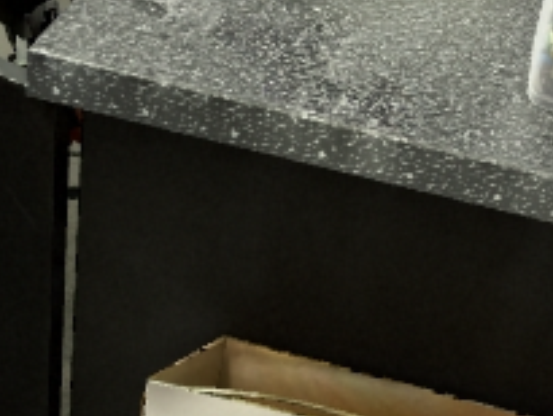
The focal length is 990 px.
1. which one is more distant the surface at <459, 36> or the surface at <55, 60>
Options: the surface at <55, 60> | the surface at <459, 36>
the surface at <459, 36>
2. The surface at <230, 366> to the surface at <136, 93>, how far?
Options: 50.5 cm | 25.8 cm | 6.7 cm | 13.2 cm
25.8 cm
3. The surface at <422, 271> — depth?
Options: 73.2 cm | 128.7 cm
73.2 cm
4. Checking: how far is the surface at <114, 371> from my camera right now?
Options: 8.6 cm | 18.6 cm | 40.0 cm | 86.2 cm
86.2 cm
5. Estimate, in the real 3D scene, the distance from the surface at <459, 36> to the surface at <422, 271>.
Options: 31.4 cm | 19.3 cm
19.3 cm
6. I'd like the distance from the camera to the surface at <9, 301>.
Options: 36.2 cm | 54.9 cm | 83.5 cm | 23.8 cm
83.5 cm
